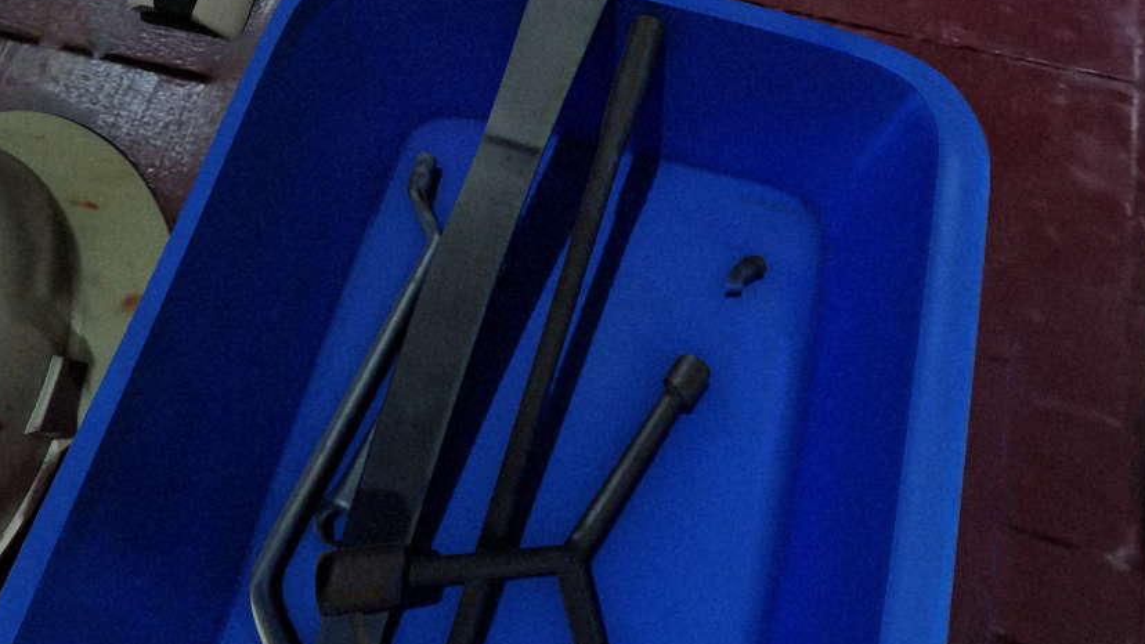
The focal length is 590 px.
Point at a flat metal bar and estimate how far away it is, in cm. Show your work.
Pixel: (436, 365)
Opposite edges: (444, 228), (507, 251)
Size in the image = √((507 − 444)² + (251 − 228)²) = 67 px
Physical size ≈ 2.6 cm
Distance = focal length × physical size ÷ size in the image = 590 × 2.6 ÷ 67 = 22.9 cm
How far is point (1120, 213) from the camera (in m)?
0.283
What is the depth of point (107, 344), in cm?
25.6
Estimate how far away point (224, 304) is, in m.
0.212
